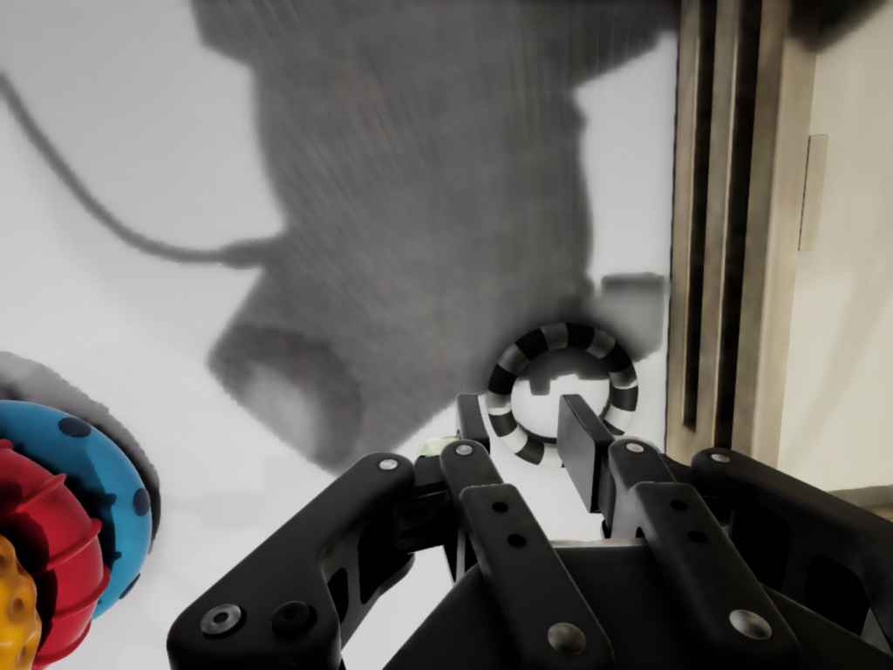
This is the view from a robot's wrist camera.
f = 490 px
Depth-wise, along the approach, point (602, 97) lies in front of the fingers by 3.7 cm.
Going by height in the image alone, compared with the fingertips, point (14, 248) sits higher.
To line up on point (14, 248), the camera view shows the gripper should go up.
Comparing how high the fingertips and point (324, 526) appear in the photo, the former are higher.
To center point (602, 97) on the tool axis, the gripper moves 3.2 cm right and 10.6 cm up.
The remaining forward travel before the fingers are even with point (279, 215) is 3.2 cm.
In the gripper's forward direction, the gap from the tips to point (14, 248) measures 3.0 cm.
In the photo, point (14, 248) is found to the left of the gripper.
